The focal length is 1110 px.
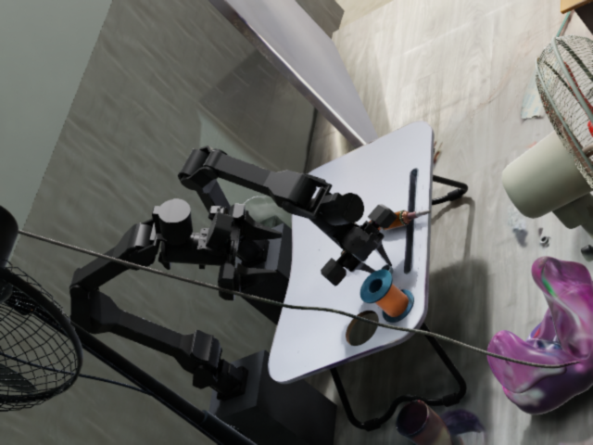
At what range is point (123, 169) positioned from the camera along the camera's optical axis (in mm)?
2576

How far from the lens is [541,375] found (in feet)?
6.682

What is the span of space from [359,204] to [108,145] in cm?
73.2

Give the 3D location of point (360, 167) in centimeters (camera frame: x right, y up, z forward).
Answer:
(14.7, 12.5, 252.9)

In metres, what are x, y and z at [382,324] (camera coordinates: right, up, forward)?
(0.154, -0.184, 1.998)

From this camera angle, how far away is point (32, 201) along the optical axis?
232.9 centimetres

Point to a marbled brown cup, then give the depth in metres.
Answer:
(416, 415), 2.209 metres

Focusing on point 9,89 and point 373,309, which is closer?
point 373,309

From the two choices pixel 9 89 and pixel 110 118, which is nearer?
pixel 9 89

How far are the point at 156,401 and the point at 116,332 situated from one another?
27.1cm

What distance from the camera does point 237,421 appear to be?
2336 mm

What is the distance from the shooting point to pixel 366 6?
3534 mm

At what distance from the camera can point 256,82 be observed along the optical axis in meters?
3.108

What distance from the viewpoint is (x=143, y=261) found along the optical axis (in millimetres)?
2013

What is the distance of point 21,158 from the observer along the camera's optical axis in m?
2.343

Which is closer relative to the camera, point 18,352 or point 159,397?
point 159,397

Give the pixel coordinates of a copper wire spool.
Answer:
(372, 292)

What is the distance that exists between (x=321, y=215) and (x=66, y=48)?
802 millimetres

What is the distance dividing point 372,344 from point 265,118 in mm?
1099
